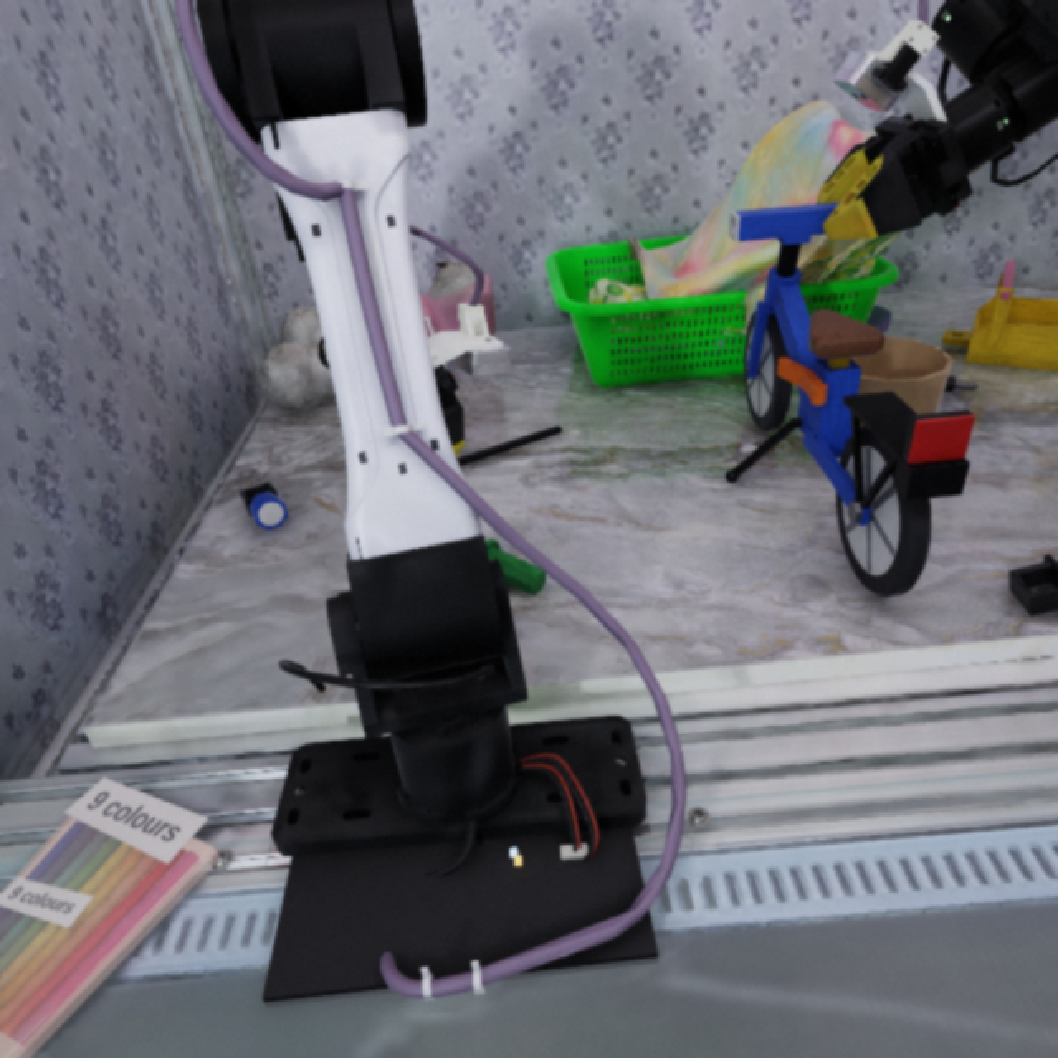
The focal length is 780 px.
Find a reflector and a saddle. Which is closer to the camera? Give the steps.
Reflector: at (954, 427), depth ≈ 44.5 cm
Saddle: at (835, 343), depth ≈ 55.6 cm
Compare the depths: 44.5 < 55.6
Answer: reflector
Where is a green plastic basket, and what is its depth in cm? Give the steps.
Position in the image: (595, 333)
Edges: (572, 319), (743, 302)
Span in the image = √((743 − 572)² + (319 − 302)²) = 172 px
Actual span ≈ 18.3 cm
Distance from the camera = focal length × actual span / span in the image = 780 × 18.3 / 172 = 83.0 cm
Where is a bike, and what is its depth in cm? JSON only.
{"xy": [876, 496], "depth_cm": 52.6}
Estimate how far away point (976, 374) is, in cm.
85.4
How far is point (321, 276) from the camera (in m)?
0.346
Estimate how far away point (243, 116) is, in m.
0.341
